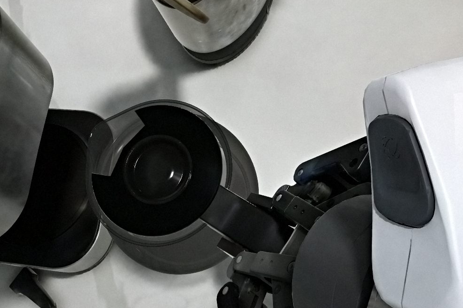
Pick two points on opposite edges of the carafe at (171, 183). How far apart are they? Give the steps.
Actual size: about 13.0 cm
Edge pixels: (126, 109), (219, 262)
Apparent size = sqrt((219 - 126)^2 + (262 - 109)^2) = 179 px
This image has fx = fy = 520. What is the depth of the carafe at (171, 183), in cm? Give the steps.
Depth = focal length * actual size / apparent size = 520 * 13.0 / 179 = 37.8 cm
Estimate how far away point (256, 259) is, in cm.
27.3
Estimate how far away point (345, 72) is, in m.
0.491
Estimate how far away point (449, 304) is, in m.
0.129
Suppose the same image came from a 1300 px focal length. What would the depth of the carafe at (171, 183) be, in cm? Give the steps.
Depth = focal length * actual size / apparent size = 1300 * 13.0 / 179 = 94.4 cm
